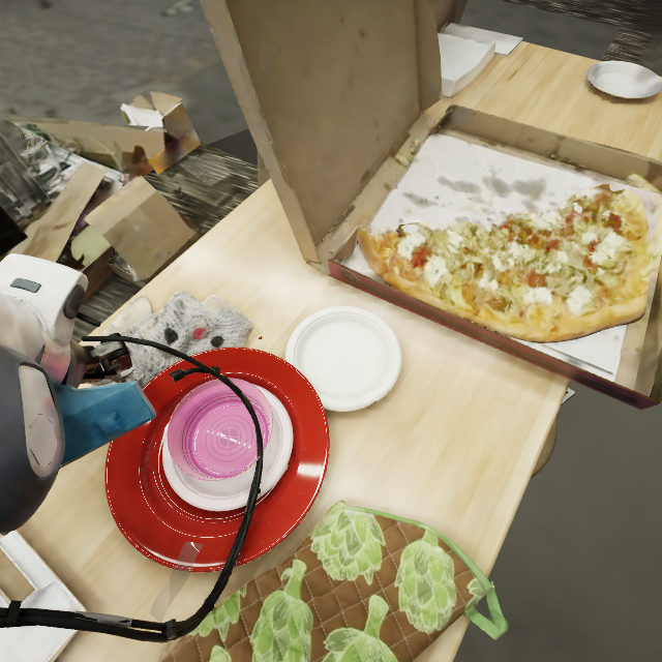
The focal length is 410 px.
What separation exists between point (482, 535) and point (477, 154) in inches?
26.01

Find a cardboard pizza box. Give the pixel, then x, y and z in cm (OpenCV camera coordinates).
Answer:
[363,98], at (5.2, -36.7, 64.8)

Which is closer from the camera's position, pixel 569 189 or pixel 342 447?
pixel 342 447

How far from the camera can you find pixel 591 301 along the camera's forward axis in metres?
0.58

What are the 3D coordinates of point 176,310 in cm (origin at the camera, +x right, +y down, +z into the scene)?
(-22.8, -3.0, 60.3)

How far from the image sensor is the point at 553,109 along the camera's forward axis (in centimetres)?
86.9

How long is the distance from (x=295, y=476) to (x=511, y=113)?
0.85 metres

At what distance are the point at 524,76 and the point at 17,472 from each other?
3.794 ft

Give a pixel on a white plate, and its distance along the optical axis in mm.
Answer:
(354,356), 552 mm

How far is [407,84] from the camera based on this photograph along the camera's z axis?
0.75 metres

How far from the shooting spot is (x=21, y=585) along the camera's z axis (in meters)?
0.43

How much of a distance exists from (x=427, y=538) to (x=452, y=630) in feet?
0.28

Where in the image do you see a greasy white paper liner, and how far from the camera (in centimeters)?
(485, 178), 74.3 centimeters

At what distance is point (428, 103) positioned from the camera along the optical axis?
0.82 m

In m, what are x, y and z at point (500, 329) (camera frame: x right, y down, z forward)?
(0.234, -0.002, 0.567)

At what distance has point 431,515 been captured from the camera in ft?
1.50

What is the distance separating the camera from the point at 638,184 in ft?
2.39

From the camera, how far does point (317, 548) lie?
0.41 meters

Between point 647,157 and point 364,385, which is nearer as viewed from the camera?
point 364,385

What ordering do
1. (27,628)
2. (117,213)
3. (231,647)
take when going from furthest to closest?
(117,213) > (27,628) > (231,647)
